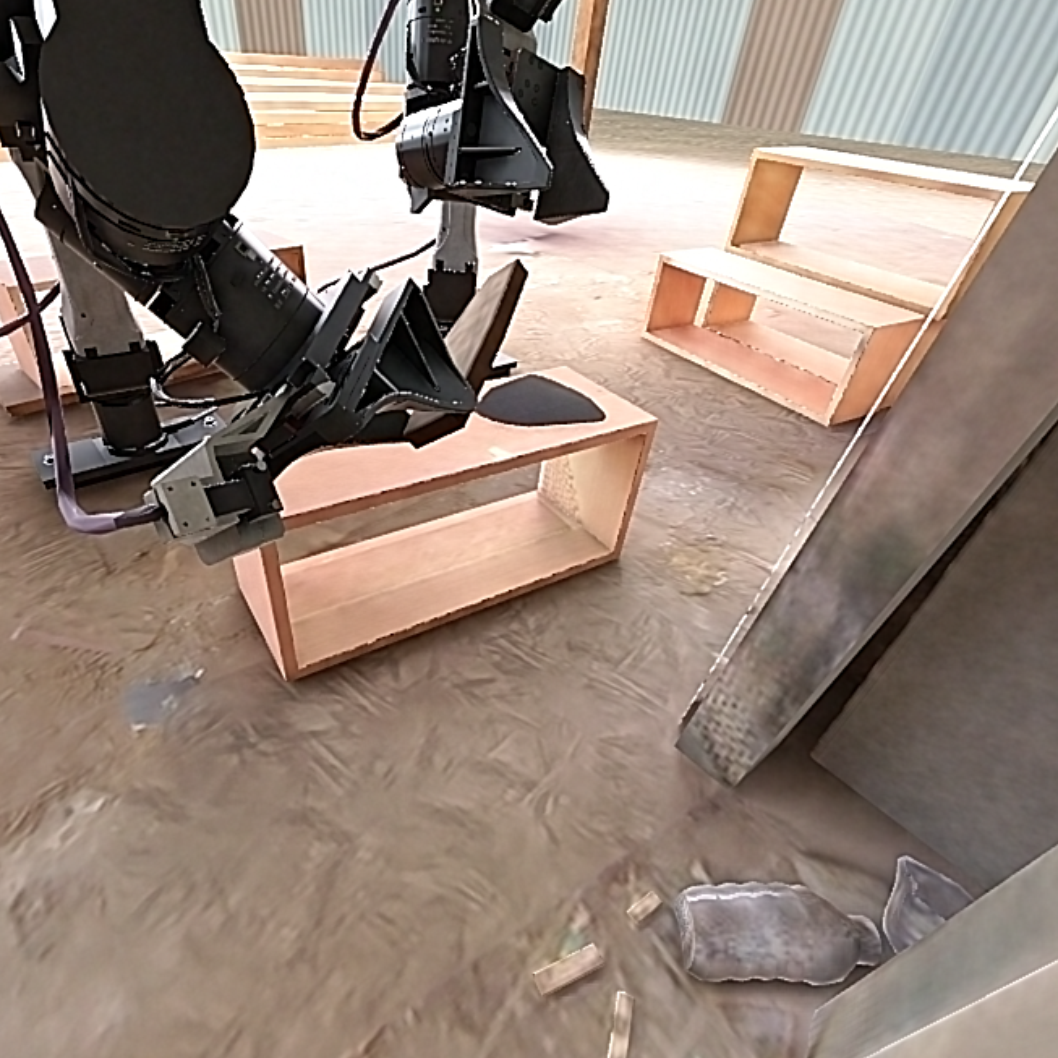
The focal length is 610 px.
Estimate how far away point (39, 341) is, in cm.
24.4
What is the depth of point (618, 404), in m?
0.543
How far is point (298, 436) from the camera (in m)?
0.278
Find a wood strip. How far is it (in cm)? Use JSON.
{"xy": [475, 331], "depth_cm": 39.5}
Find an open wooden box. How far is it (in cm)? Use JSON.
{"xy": [456, 550], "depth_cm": 60.1}
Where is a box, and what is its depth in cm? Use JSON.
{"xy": [673, 276], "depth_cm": 107.5}
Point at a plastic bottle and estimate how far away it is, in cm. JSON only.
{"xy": [783, 938], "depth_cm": 33.0}
